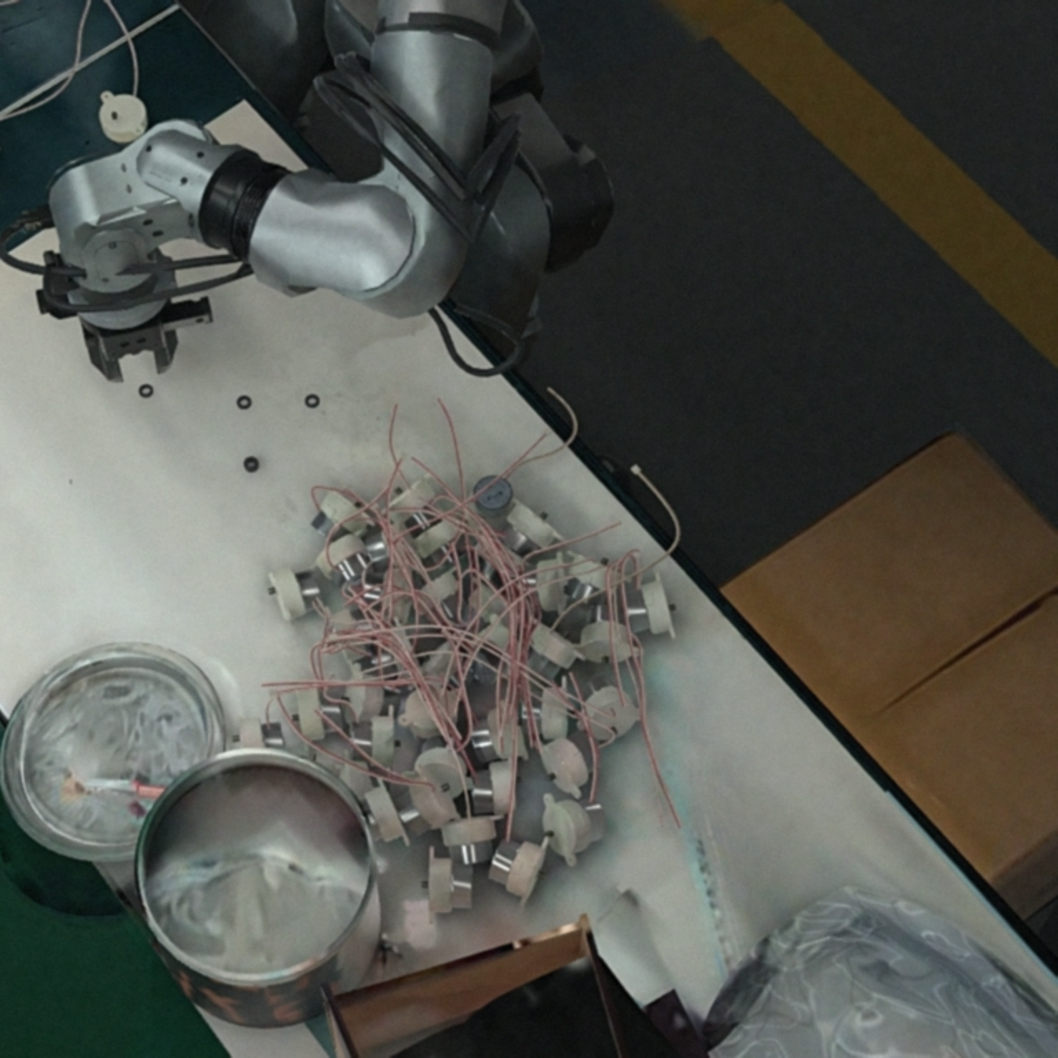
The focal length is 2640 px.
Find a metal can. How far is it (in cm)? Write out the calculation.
Position in the image: (239, 871)
Edge pixels: (248, 748), (265, 1028)
Size in pixels = √((265 - 248)² + (1028 - 748)²) = 281 px
Physical size ≈ 15.9 cm
Distance from the camera = focal length · physical size / size in pixels = 2640 · 15.9 / 281 = 149.4 cm
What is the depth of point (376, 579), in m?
1.59
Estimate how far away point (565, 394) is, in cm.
251.3
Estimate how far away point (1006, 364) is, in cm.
250.6
